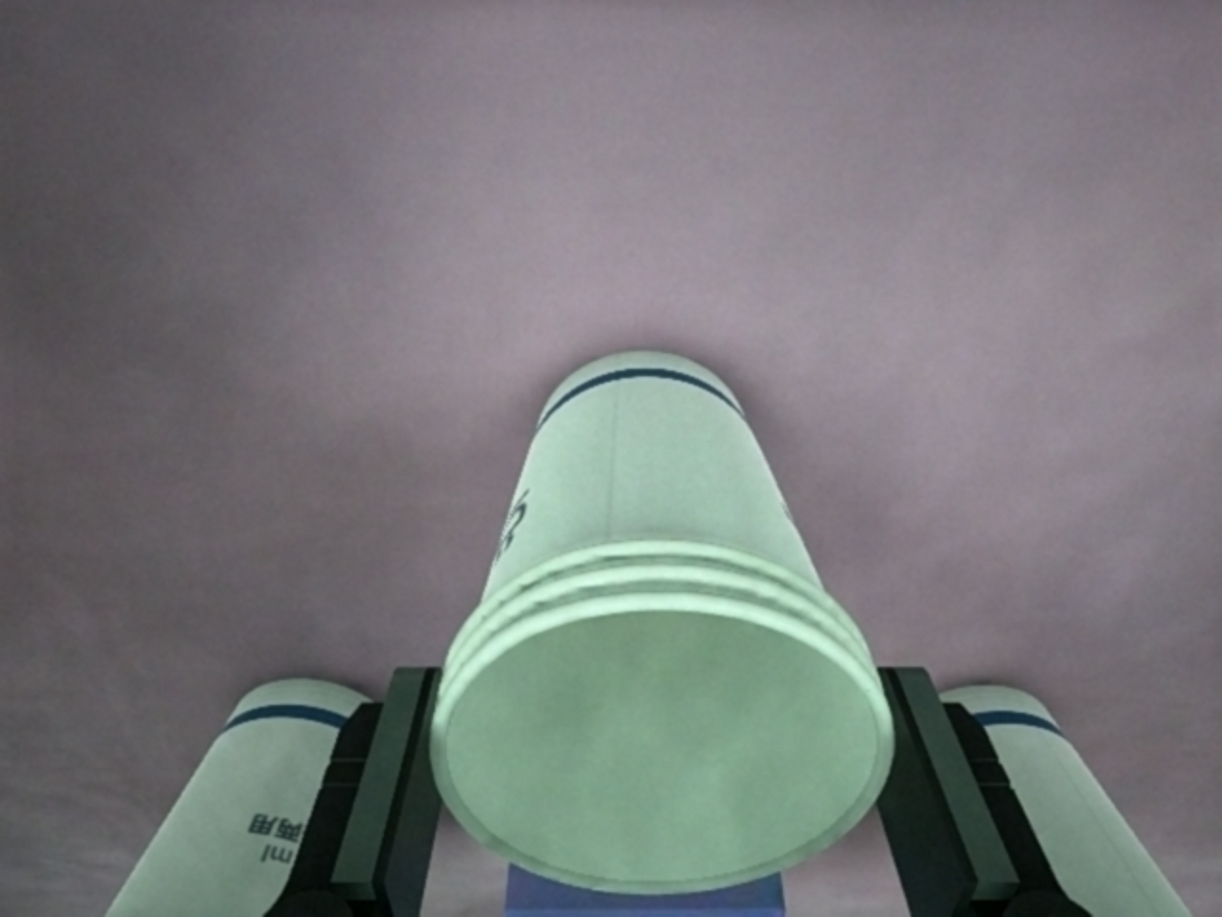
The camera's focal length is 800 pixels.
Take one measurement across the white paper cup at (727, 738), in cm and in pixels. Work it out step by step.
Physical span ≈ 7.0 cm
Edges: (430, 738), (895, 738)
Apparent span = 895 − 430 = 465 px
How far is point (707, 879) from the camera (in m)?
0.143
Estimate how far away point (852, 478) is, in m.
0.212
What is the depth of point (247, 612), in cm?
23.9
